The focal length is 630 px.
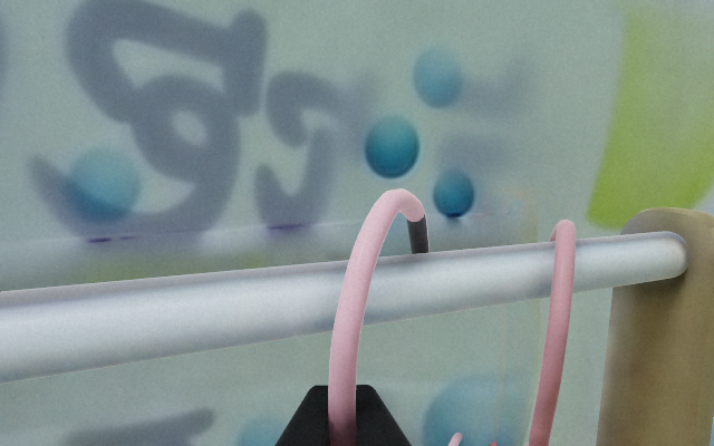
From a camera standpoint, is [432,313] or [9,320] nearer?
[9,320]

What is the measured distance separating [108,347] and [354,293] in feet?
0.12

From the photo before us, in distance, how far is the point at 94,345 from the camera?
86mm

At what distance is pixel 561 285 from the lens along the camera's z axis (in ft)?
0.41

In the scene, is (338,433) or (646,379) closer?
(338,433)

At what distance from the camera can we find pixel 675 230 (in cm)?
16.3

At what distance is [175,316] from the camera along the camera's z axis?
0.301ft

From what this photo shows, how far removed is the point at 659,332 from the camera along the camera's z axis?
0.17 meters

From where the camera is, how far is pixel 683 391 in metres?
0.16

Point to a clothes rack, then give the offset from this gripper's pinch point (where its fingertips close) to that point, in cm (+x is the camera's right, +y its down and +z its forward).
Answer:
(132, 319), offset (-2.9, -2.1, -2.5)

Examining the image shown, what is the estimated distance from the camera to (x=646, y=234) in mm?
158

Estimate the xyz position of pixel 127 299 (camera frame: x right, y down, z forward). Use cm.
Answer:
(-3.2, 1.1, 9.0)

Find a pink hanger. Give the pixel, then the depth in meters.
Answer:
(557,300), 0.125 meters

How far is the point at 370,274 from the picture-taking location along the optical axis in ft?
0.32

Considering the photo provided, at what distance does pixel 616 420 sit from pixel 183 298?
0.14 meters

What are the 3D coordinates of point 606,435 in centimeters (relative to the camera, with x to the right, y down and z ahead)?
(7.1, 6.1, 18.0)

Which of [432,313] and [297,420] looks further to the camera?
[432,313]

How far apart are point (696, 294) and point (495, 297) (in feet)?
0.22

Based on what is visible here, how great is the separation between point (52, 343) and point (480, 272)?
0.249 ft
